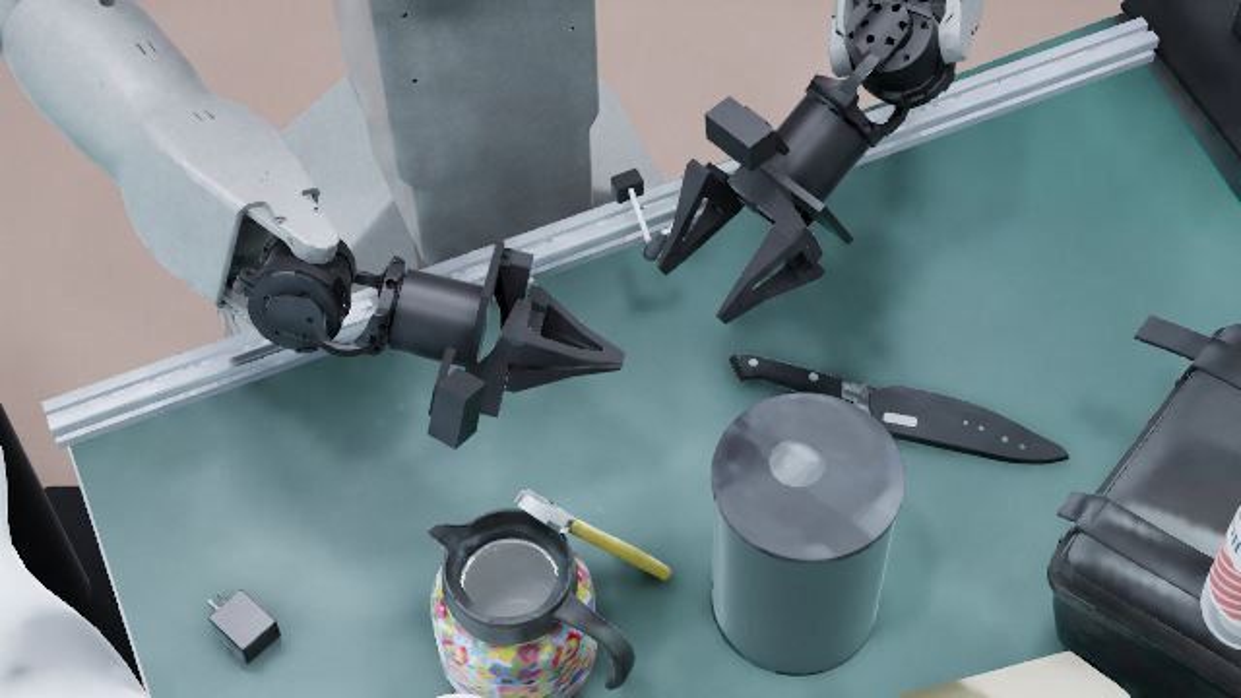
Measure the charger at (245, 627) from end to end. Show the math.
True span ~ 4.6 cm
Edge pixels: (223, 605), (267, 649)
Span in the image = sqrt((267 - 223)**2 + (649 - 605)**2) = 62 px
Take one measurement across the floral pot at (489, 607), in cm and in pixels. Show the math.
True span ~ 11.4 cm
Edge pixels: (432, 624), (593, 591)
Span in the image = sqrt((593 - 432)**2 + (624 - 591)**2) = 164 px
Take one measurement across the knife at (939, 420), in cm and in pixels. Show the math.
True span ~ 26.0 cm
Edge pixels: (736, 376), (1064, 448)
Span in the image = sqrt((1064 - 736)**2 + (448 - 376)**2) = 336 px
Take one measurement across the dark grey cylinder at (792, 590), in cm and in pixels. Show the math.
True span ~ 11.8 cm
Edge pixels: (714, 579), (878, 603)
Span in the image = sqrt((878 - 714)**2 + (603 - 579)**2) = 166 px
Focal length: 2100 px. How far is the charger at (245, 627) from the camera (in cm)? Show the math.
Depth = focal length * true span / span in the image = 2100 * 4.6 / 62 = 155.8 cm
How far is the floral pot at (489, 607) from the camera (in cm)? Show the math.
Depth = focal length * true span / span in the image = 2100 * 11.4 / 164 = 146.0 cm
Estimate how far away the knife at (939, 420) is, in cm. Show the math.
Depth = focal length * true span / span in the image = 2100 * 26.0 / 336 = 162.5 cm
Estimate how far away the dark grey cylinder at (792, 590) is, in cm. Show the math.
Depth = focal length * true span / span in the image = 2100 * 11.8 / 166 = 149.3 cm
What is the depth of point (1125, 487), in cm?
146.8
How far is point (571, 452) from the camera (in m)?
1.635
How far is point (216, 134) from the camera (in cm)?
143.3
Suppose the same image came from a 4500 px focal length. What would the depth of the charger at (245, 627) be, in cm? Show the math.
Depth = focal length * true span / span in the image = 4500 * 4.6 / 62 = 333.9 cm
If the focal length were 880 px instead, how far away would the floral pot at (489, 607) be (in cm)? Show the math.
Depth = focal length * true span / span in the image = 880 * 11.4 / 164 = 61.2 cm
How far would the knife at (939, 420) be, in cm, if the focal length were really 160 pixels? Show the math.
Depth = focal length * true span / span in the image = 160 * 26.0 / 336 = 12.4 cm
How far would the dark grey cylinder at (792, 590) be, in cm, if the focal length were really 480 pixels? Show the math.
Depth = focal length * true span / span in the image = 480 * 11.8 / 166 = 34.1 cm
